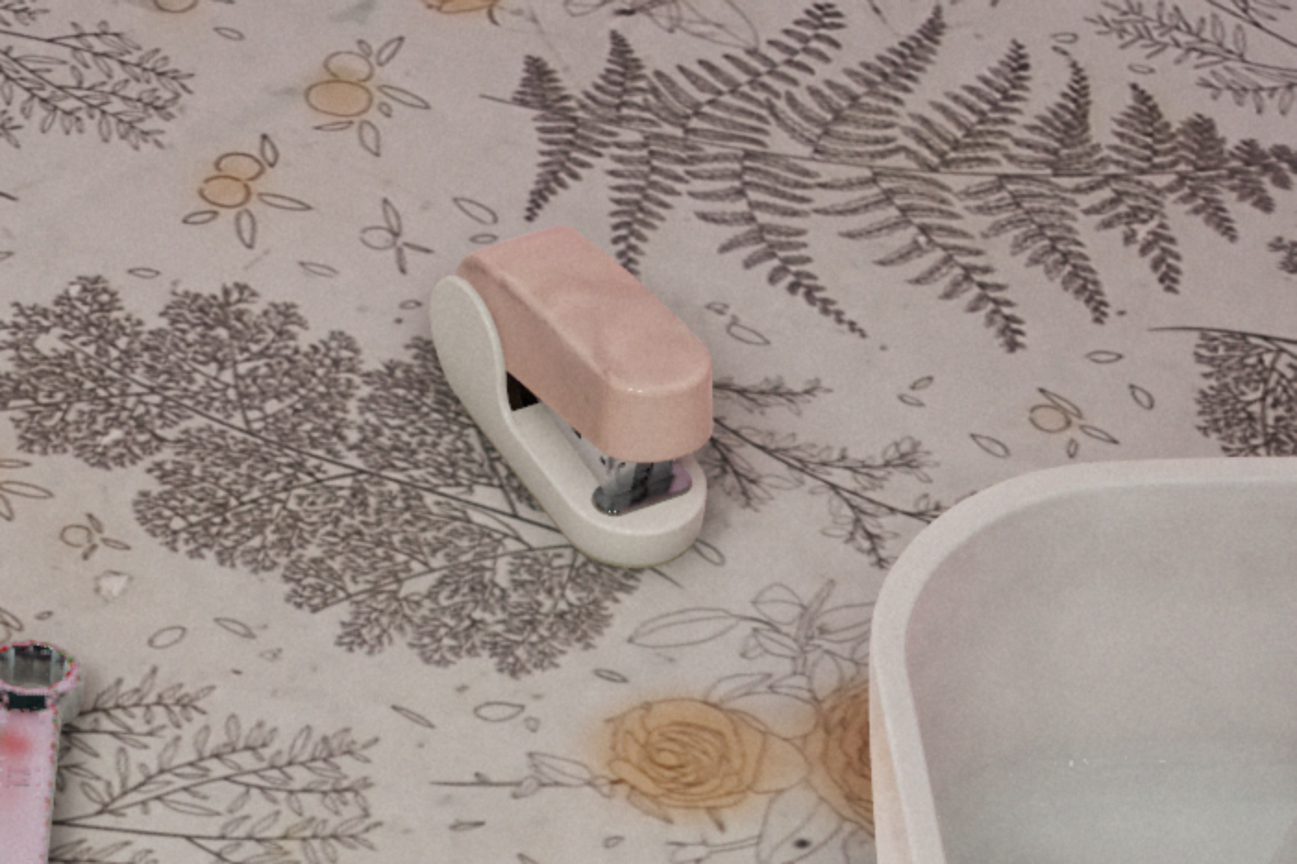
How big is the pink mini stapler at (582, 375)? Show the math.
Real size ≈ 6.5 cm
Edge pixels: (482, 248), (701, 525)
Size in pixels = √((701 - 482)² + (525 - 248)²) = 353 px
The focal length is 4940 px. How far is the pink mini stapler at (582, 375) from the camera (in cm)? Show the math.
Distance = focal length × real size / size in pixels = 4940 × 6.5 / 353 = 91.0 cm
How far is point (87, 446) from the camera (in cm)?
90.3
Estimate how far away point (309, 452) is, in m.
0.905
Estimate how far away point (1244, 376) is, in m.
0.935
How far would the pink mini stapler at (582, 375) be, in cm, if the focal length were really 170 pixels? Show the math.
Distance = focal length × real size / size in pixels = 170 × 6.5 / 353 = 3.1 cm
